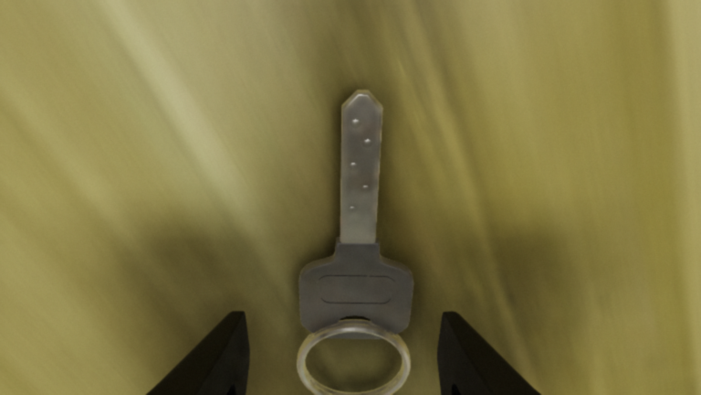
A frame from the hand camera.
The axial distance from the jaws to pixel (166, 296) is 0.4 in.
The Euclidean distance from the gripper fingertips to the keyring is 0.7 in.
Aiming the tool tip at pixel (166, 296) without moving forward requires 1.7 in left and 0.1 in up.
